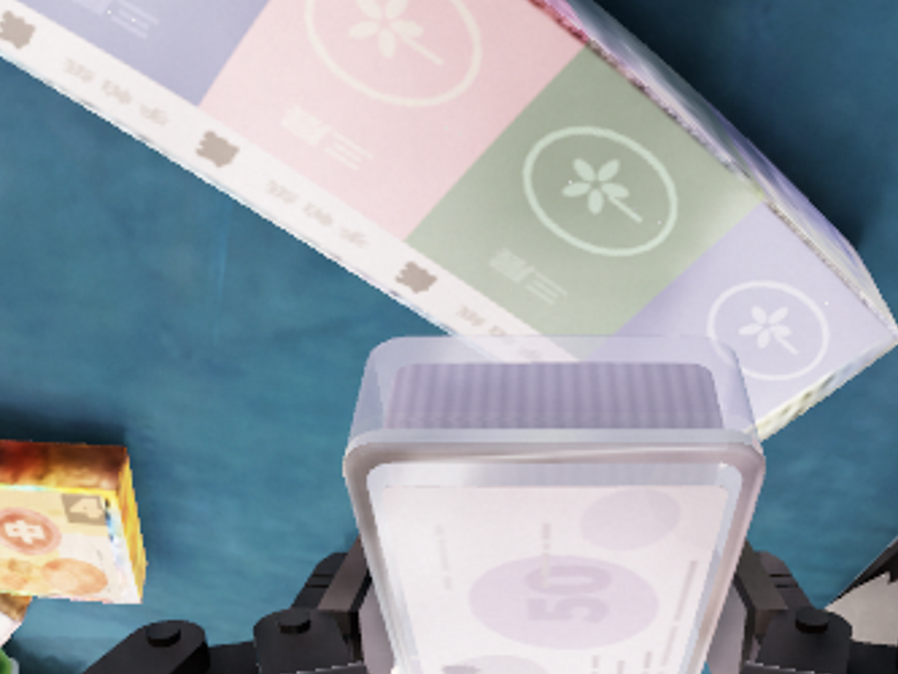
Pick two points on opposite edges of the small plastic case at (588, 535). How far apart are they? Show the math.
True size ≈ 5.7 cm
Opposite edges: (361, 535), (746, 535)
Size in the image = 746 - 361 = 385 px
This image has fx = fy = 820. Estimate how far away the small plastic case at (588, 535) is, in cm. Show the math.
Distance from the camera = focal length · true size / size in the image = 820 · 5.7 / 385 = 12.1 cm
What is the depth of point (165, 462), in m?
0.295
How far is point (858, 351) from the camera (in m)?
0.196
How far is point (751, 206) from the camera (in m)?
0.168
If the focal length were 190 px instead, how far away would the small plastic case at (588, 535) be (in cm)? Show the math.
Distance from the camera = focal length · true size / size in the image = 190 · 5.7 / 385 = 2.8 cm
